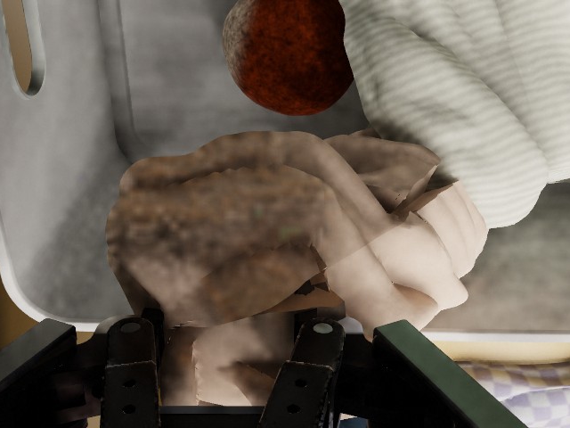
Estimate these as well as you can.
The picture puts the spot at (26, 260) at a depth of 11.6 inches.
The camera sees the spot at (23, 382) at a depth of 6.0 inches.
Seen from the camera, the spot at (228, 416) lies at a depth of 5.6 inches.
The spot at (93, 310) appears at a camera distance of 11.7 inches.
